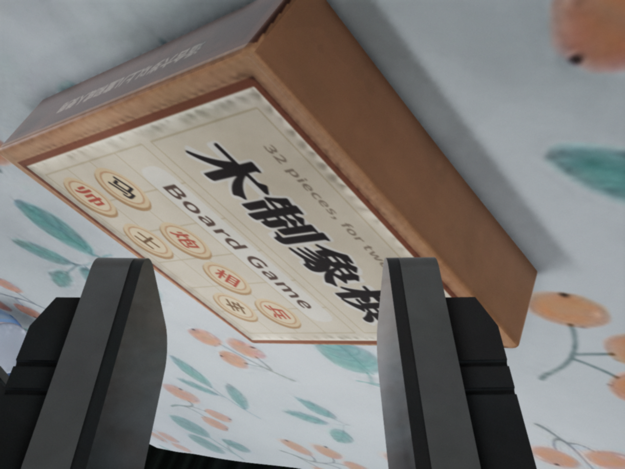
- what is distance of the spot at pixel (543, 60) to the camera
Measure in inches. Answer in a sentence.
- Measured from the camera, the spot at pixel (543, 60) is 5.2 inches away.
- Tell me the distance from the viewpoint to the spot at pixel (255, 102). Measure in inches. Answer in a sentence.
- From the lens, the spot at pixel (255, 102) is about 5.4 inches away.
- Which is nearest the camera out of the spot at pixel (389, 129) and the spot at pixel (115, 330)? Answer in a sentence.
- Checking the spot at pixel (389, 129) against the spot at pixel (115, 330), the one with less depth is the spot at pixel (115, 330).
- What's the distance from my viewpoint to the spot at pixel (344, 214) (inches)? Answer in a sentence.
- From the viewpoint of this photo, the spot at pixel (344, 214) is 6.3 inches away.
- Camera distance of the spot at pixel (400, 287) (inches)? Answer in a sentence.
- The range from the camera to the spot at pixel (400, 287) is 3.6 inches.
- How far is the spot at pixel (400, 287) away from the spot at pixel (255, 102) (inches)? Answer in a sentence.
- As the crow flies, the spot at pixel (400, 287) to the spot at pixel (255, 102) is 2.4 inches.
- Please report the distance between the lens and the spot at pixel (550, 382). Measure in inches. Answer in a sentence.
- The distance between the lens and the spot at pixel (550, 382) is 9.9 inches.
